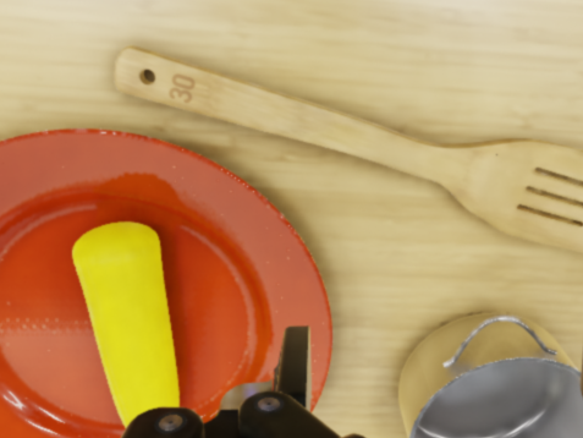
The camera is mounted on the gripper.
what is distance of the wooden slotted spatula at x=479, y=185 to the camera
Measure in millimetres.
The wooden slotted spatula at x=479, y=185 has a depth from the camera of 314 mm.
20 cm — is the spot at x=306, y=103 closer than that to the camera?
No
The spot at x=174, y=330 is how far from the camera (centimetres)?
The spot at x=174, y=330 is at a depth of 35.6 cm.
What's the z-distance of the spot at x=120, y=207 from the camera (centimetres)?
The distance between the lens and the spot at x=120, y=207 is 32.2 cm.
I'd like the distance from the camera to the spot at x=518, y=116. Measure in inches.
From the lens, the spot at x=518, y=116 is about 12.1 in away.
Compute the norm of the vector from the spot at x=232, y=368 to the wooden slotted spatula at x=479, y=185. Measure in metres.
As the crow flies, the spot at x=232, y=368 to the wooden slotted spatula at x=479, y=185 is 0.193 m.
